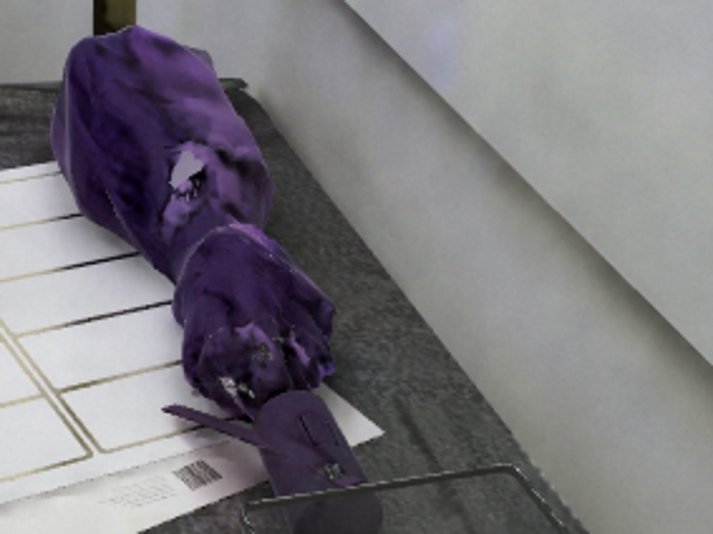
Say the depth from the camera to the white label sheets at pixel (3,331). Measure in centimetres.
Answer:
73.1 cm
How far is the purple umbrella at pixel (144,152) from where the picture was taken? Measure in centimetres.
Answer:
80.9 cm
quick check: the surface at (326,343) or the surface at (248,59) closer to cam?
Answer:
the surface at (326,343)
